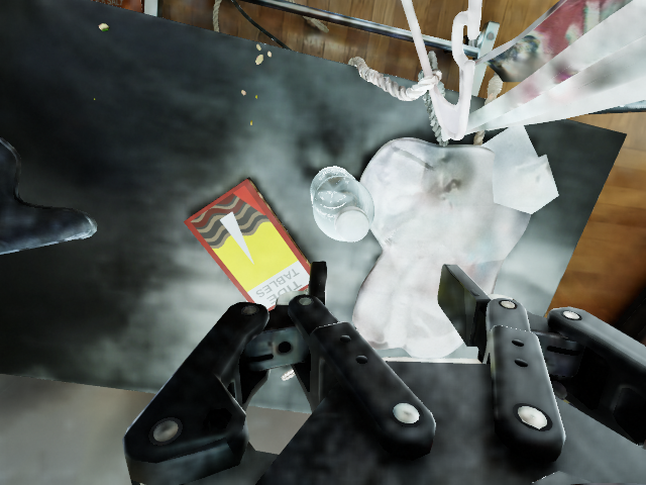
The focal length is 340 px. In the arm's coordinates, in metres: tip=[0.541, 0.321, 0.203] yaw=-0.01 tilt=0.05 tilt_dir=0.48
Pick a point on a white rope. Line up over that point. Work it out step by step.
White rope: pixel (381, 83)
Spot straight below the gripper: (350, 218)
Offset right in the picture ≈ 0.037 m
Offset up in the picture ≈ 0.115 m
Picture right, in the arm's axes = (cos(yaw), sin(yaw)) = (cos(-0.01), sin(-0.01)) = (1.000, -0.010)
Picture up, in the arm's axes = (-sin(yaw), cos(yaw)) = (0.010, 1.000)
Move = offset right × picture right + offset up × picture up = 0.037 × (1.000, -0.010) + 0.115 × (0.010, 1.000) = (0.038, 0.115) m
Goal = tip + move = (0.541, 0.321) + (0.038, 0.115) = (0.579, 0.436) m
Length of the move = √(0.038² + 0.115²) = 0.121 m
Lined up before the move (within 0.02 m)? 0.121 ≥ 0.02, so no
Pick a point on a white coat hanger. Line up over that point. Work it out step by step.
White coat hanger: pixel (446, 112)
Spot straight below the gripper: (350, 218)
Offset right in the picture ≈ 0.089 m
Offset up in the picture ≈ 0.087 m
Picture right, in the arm's axes = (cos(yaw), sin(yaw)) = (cos(-0.01), sin(-0.01)) = (1.000, -0.010)
Picture up, in the arm's axes = (-sin(yaw), cos(yaw)) = (0.010, 1.000)
Move = offset right × picture right + offset up × picture up = 0.089 × (1.000, -0.010) + 0.087 × (0.010, 1.000) = (0.090, 0.086) m
Goal = tip + move = (0.541, 0.321) + (0.090, 0.086) = (0.631, 0.407) m
Length of the move = √(0.090² + 0.086²) = 0.124 m
Lined up before the move (within 0.02 m)? 0.124 ≥ 0.02, so no
